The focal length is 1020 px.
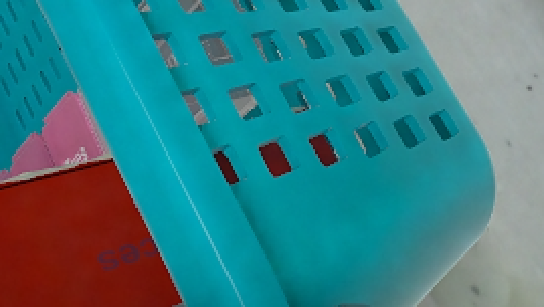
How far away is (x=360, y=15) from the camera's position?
0.687 feet

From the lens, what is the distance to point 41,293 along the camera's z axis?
0.20 meters

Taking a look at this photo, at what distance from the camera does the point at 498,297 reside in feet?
1.13

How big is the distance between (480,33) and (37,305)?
0.18 meters

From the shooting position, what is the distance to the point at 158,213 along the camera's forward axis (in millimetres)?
135

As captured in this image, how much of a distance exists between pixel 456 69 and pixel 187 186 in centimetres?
21.8

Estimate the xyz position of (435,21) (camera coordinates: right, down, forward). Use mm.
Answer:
(54, -44, 336)

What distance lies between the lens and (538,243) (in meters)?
0.33

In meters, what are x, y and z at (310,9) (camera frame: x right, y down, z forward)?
(0.007, -0.028, 0.197)

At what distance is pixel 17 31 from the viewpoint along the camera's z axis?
14.39 inches

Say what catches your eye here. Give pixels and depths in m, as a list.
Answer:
- teal basket (85, 21): 0.139 m

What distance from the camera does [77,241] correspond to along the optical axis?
0.20 meters

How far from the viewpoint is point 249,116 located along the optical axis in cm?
27.8
